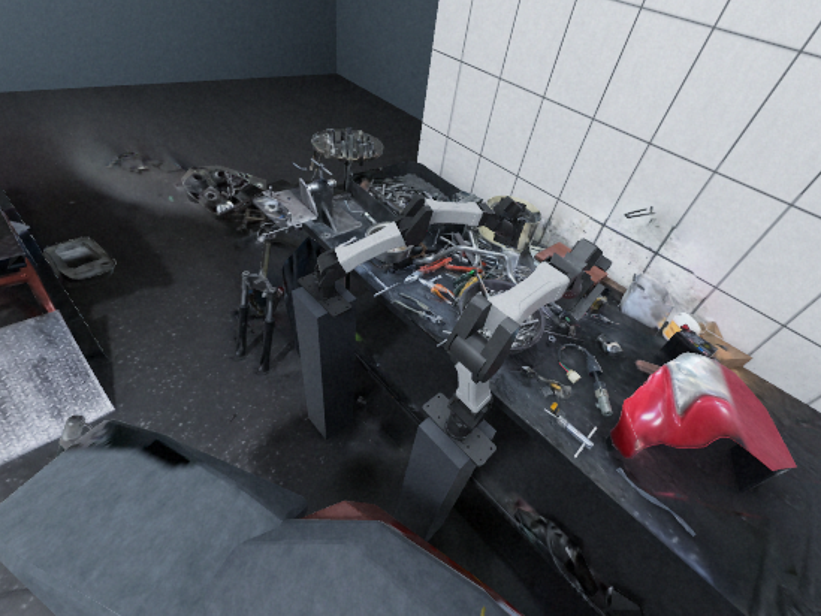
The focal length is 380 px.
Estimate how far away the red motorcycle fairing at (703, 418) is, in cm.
91.9
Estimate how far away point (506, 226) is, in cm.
126.8
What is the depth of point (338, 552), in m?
0.705
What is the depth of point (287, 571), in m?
0.675
